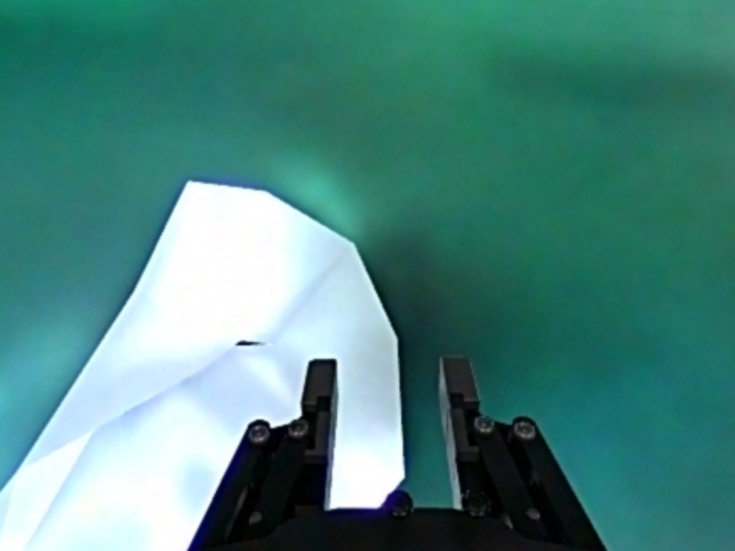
Q1. The spot at (690, 310) to the spot at (651, 127), how far? Report lengths in centimetres. Round it.
A1. 8 cm.

Q2. what is distance of the spot at (486, 68) to the camera
Report lengths in centimetres. Round it.
A2. 26 cm.

Q3. Checking: how far is the spot at (486, 68) from the spot at (494, 361)? Report lengths in centimetres. Round it.
A3. 13 cm.

Q4. distance camera the spot at (331, 331)
Report lengths in centimetres. Round it.
A4. 22 cm.

Q5. What distance is there between the spot at (359, 477) and the spot at (348, 176)? Report lengths in centimetres. Round it.
A5. 11 cm.

